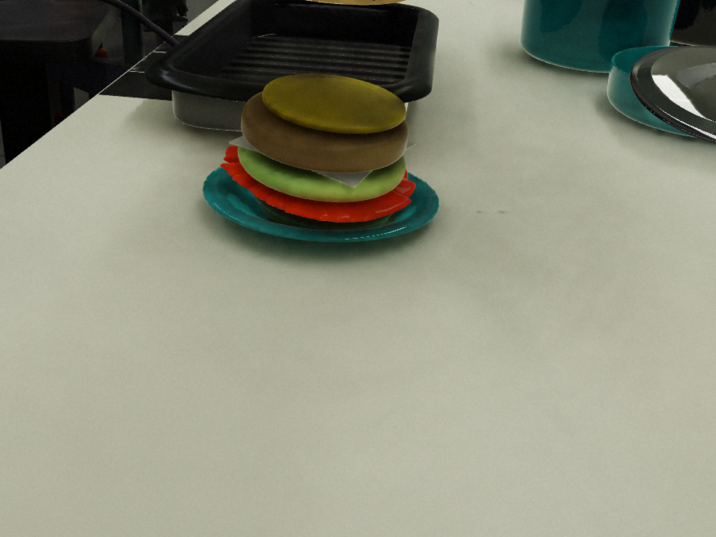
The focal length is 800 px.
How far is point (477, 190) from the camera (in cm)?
37.8
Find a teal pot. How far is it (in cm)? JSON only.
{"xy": [577, 27], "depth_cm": 55.7}
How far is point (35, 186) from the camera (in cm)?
35.8
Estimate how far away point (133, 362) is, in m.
0.247
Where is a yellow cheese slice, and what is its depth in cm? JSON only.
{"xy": [340, 101], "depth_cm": 32.1}
